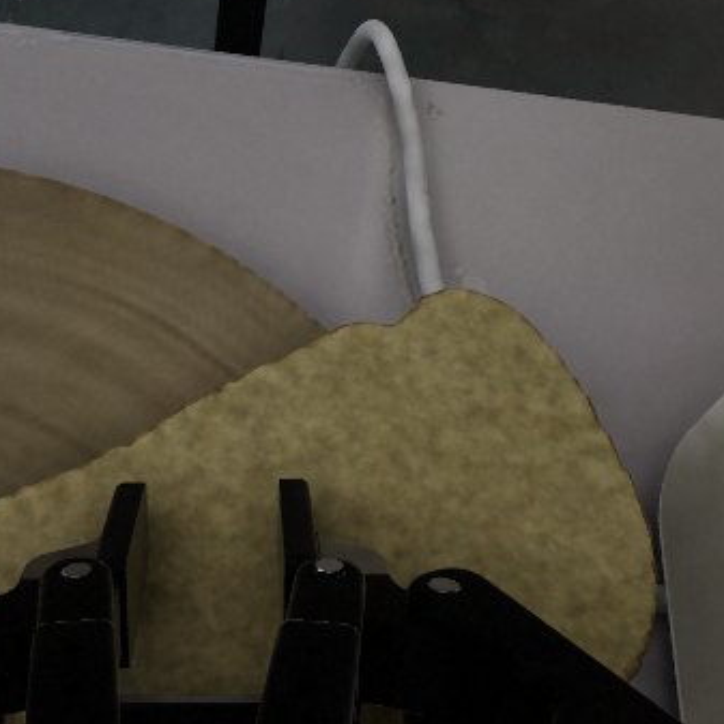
### Which is at a greater distance from the camera, the surface at (628, 389) or the surface at (84, 374)?
Options: the surface at (84, 374) | the surface at (628, 389)
the surface at (628, 389)

### Kindly provide the distance between the surface at (84, 374) and the surface at (248, 396).
Options: 35.5 cm | 4.8 cm | 18.3 cm | 9.4 cm
4.8 cm

### depth of the surface at (604, 18)
Options: 300.6 cm | 568.1 cm | 159.1 cm
159.1 cm

### What is the distance between the camera and the surface at (604, 490)?
Options: 43.7 cm | 23.1 cm | 12.2 cm
23.1 cm

